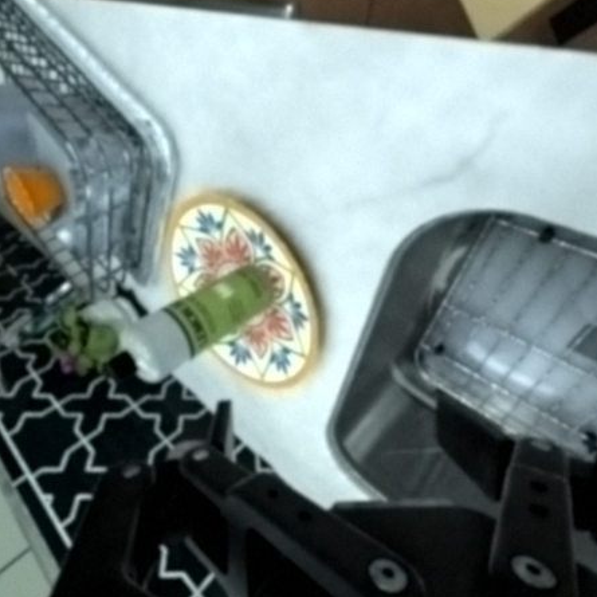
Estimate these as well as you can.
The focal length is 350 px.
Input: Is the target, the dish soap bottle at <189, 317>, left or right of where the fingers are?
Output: left
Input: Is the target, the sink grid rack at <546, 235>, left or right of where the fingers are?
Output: right
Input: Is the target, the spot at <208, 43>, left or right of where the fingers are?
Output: left
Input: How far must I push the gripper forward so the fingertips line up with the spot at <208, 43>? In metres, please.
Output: ~0.224 m
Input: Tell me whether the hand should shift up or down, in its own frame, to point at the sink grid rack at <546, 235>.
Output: up
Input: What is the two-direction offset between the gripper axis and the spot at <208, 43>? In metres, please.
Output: left by 0.075 m / up by 0.266 m
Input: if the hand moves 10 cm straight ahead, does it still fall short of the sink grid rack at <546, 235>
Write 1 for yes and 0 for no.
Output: 1
